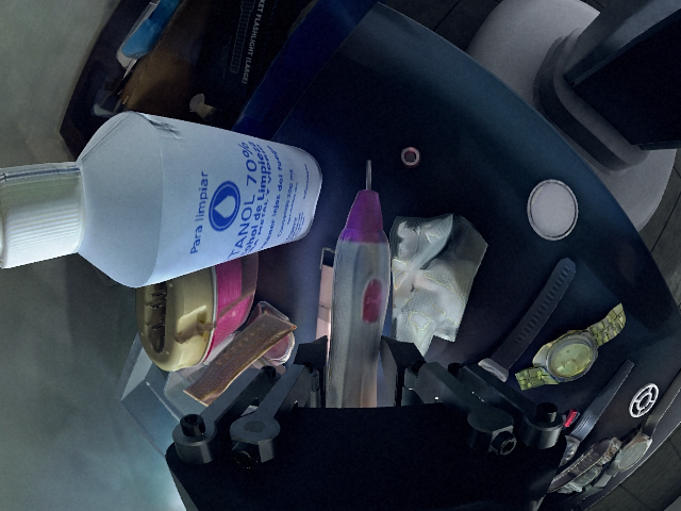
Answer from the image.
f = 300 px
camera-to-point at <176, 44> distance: 29 centimetres.
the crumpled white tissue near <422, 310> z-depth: 20 centimetres.
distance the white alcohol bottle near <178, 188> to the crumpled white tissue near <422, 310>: 17 centimetres.
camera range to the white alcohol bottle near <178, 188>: 9 centimetres.
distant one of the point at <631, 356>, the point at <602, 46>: The point at <602, 46>.
